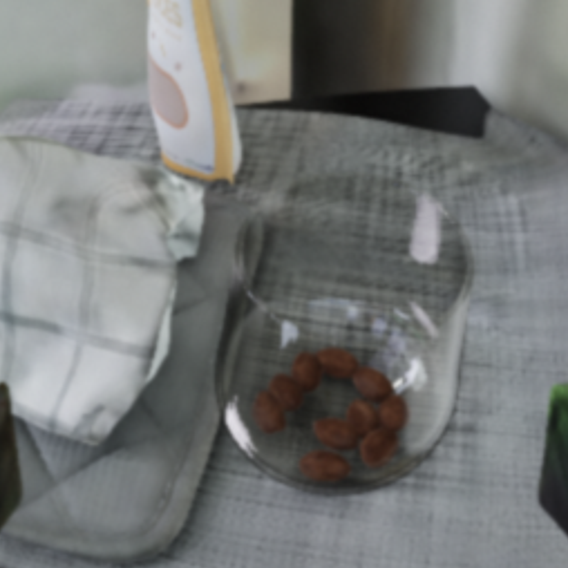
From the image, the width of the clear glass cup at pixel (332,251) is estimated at 72 mm.
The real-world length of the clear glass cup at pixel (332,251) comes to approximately 109 mm.
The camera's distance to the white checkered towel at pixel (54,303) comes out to 229 mm.
